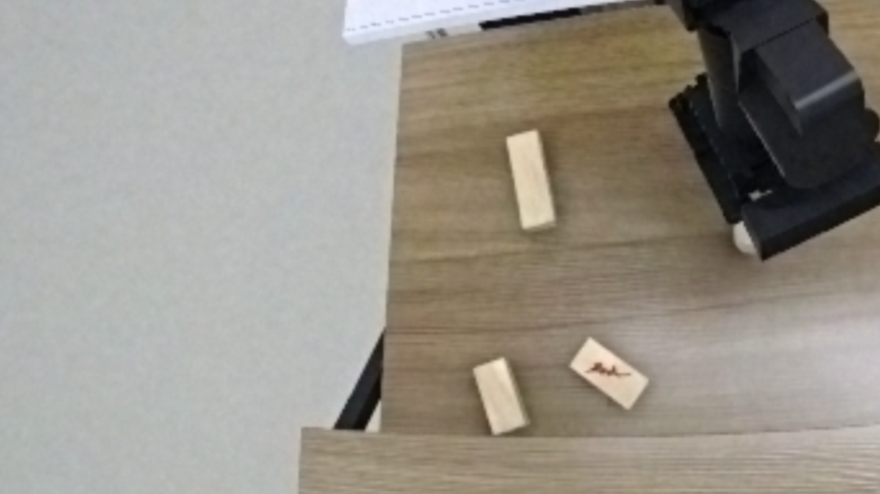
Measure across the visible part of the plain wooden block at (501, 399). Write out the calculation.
Actual size ≈ 6.1 cm
Opposite edges: (489, 363), (512, 429)
Size in the image = sqrt((512 - 489)^2 + (429 - 363)^2) = 70 px
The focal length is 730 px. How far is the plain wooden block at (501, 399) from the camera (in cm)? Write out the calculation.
Distance = focal length * actual size / size in the image = 730 * 6.1 / 70 = 63.6 cm
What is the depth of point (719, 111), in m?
0.414
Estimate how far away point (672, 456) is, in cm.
42.9
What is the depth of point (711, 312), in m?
0.568
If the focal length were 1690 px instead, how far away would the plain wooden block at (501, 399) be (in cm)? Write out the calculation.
Distance = focal length * actual size / size in the image = 1690 * 6.1 / 70 = 147.3 cm
